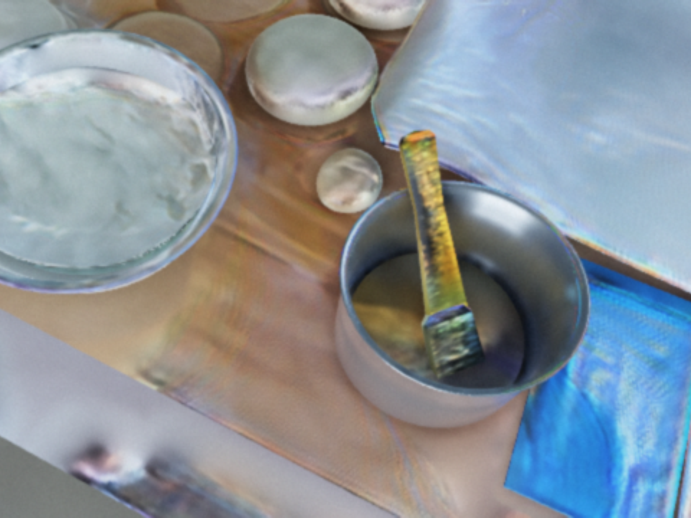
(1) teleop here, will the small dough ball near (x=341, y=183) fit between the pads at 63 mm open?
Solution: yes
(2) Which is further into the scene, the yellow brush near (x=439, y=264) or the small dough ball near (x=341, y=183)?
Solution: the small dough ball
